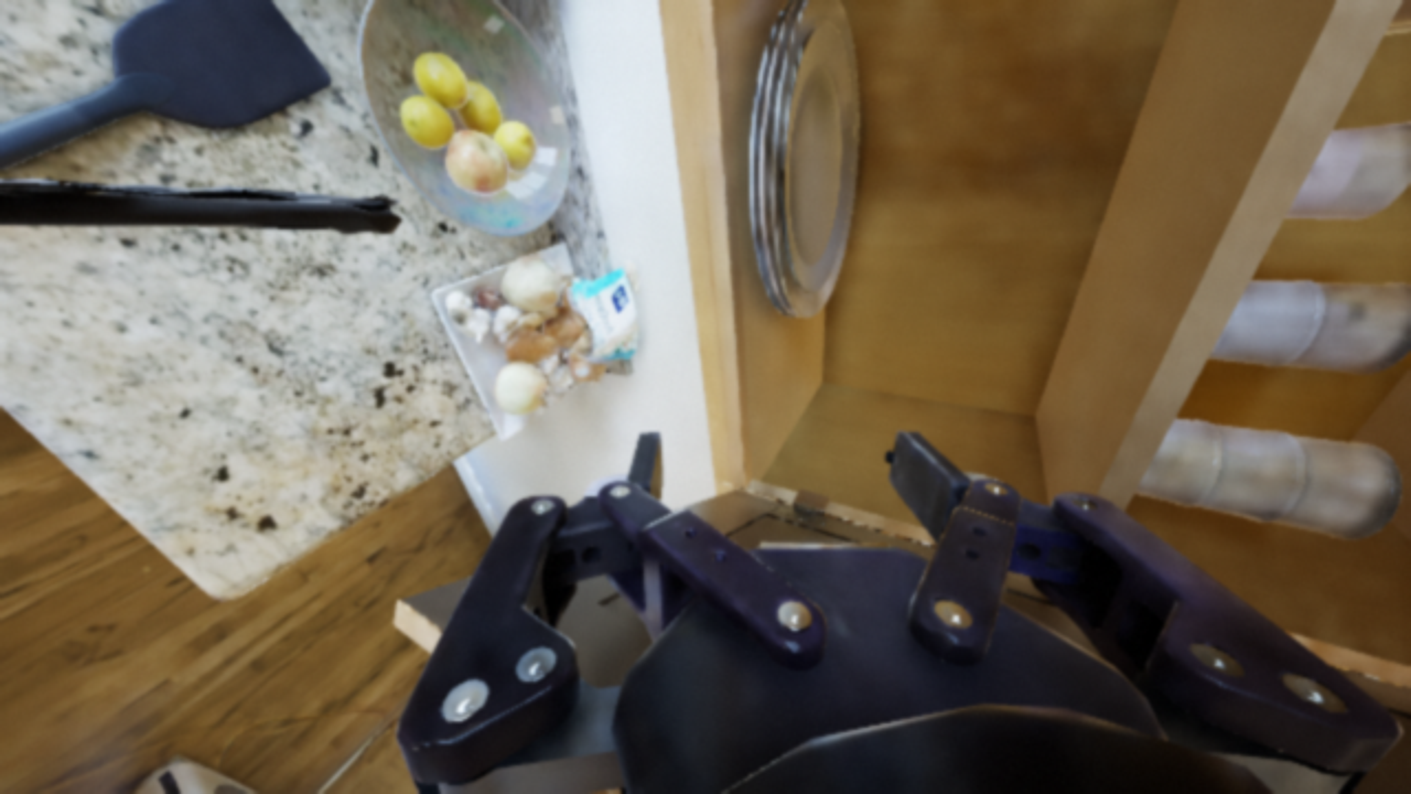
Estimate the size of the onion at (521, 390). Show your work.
Real size: about 9.0 cm
Edge pixels: (514, 361), (527, 414)
Size in the image = sqrt((527 - 514)^2 + (414 - 361)^2) = 55 px
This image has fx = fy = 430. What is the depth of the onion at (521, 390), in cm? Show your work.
Distance = focal length * real size / size in the image = 430 * 9.0 / 55 = 70.4 cm
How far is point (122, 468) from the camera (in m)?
0.418
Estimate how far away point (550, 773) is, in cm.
6.3
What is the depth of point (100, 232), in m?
0.385
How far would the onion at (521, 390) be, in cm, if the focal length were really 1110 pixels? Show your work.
Distance = focal length * real size / size in the image = 1110 * 9.0 / 55 = 181.6 cm
